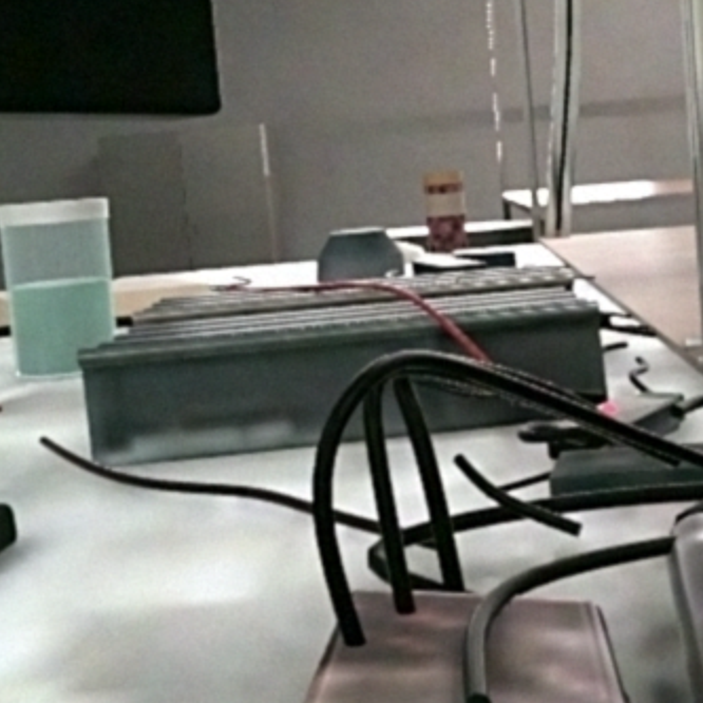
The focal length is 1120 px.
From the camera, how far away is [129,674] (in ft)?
1.007

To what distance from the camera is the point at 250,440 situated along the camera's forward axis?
0.534 meters

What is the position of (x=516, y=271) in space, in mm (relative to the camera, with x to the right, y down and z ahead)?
(109, -53, 734)

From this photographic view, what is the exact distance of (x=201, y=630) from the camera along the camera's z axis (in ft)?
1.088

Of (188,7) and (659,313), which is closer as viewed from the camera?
(188,7)

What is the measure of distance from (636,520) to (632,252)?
1.046 meters

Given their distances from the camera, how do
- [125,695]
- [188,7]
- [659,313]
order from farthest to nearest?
[659,313] > [125,695] > [188,7]

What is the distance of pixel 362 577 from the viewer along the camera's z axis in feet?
1.182

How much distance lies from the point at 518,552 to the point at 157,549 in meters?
0.129

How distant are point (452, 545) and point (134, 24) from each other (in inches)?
6.28

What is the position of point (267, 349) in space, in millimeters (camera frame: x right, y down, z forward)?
(-39, -2, 529)

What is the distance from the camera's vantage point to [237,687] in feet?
0.959

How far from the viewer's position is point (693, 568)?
27.1 cm

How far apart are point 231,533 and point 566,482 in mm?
123

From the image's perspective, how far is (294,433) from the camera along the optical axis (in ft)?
1.753

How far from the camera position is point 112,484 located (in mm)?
508
